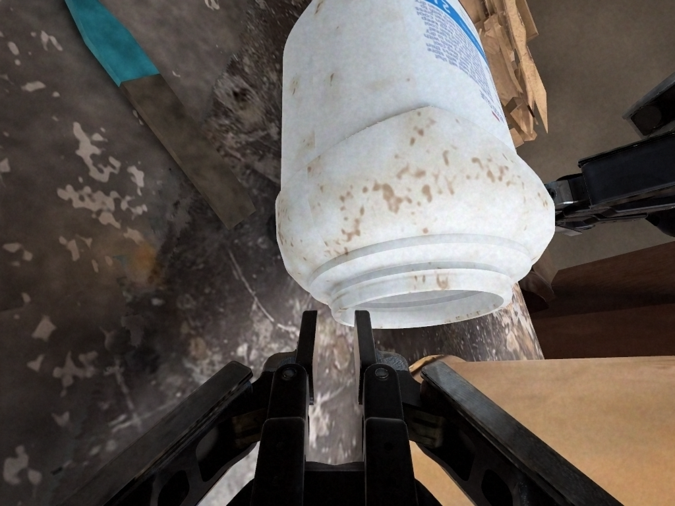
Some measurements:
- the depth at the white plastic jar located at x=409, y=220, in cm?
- Roughly 11.6cm.
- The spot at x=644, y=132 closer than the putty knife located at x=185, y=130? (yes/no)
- No.
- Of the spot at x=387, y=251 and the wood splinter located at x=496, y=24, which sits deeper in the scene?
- The wood splinter located at x=496, y=24.
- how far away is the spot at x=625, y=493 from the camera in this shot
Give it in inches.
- Roughly 4.7in.
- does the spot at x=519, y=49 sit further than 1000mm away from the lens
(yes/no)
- No.
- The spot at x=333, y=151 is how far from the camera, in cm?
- Roughly 12.9cm.
